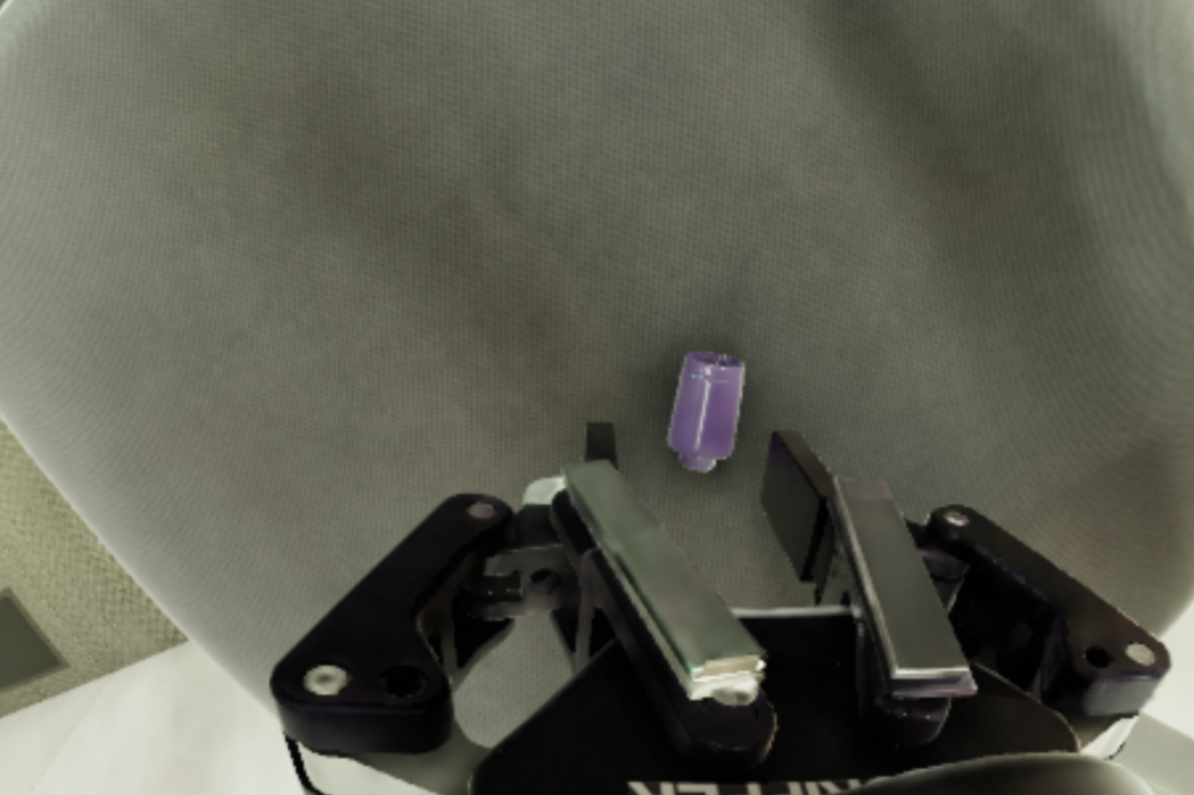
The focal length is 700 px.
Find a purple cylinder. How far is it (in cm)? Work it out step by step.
Position in the image: (706, 384)
Edge pixels: (696, 469), (715, 354)
Size in pixels = √((715 − 696)² + (469 − 354)²) = 117 px
Physical size ≈ 3.1 cm
Distance from the camera = focal length × physical size / size in pixels = 700 × 3.1 / 117 = 18.5 cm
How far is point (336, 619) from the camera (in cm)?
9.0
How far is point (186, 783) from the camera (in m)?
0.743
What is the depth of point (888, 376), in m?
0.186
